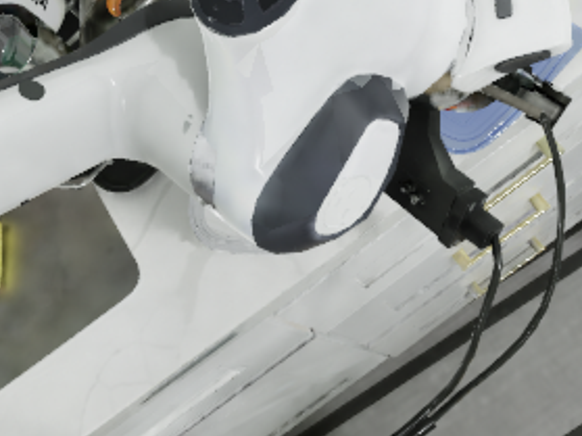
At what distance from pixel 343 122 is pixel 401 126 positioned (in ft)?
0.138

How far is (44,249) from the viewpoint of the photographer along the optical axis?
96.9cm

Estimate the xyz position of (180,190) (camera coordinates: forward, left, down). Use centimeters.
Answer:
(65.6, 10.1, -2.6)

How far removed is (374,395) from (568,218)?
0.556 metres

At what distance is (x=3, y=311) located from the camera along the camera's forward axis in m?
0.965

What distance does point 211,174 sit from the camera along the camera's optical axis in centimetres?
34.8

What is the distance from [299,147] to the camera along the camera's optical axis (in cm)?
32.2

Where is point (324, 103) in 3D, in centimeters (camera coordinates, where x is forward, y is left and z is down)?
(31.8, -1.6, -5.4)

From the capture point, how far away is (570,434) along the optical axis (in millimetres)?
1340

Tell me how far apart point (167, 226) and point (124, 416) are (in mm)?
173

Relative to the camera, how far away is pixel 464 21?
0.362 metres

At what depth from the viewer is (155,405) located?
71.3 centimetres

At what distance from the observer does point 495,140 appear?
58.8 cm

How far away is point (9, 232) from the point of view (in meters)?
0.993

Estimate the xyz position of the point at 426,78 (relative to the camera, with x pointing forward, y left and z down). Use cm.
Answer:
(37.0, -7.5, -7.7)
